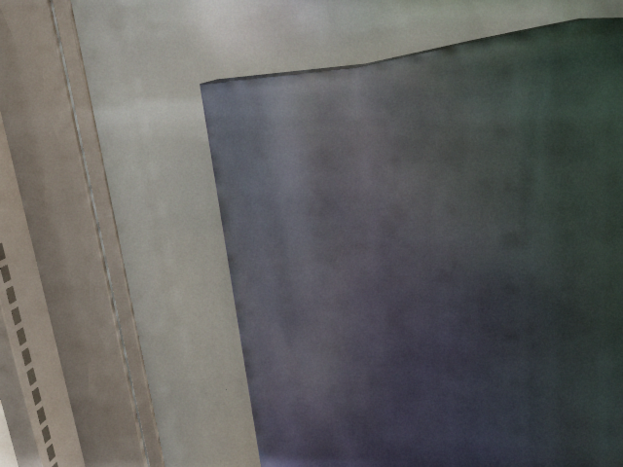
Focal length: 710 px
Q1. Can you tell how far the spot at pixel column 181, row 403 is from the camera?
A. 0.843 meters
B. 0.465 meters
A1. A

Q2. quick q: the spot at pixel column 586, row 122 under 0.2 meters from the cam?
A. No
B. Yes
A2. A

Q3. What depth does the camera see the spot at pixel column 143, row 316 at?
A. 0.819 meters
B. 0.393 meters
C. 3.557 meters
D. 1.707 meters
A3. A

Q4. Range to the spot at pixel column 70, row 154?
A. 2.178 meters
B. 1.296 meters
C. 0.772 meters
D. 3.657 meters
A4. C

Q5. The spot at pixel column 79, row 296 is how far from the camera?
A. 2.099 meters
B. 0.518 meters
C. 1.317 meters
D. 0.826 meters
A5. D

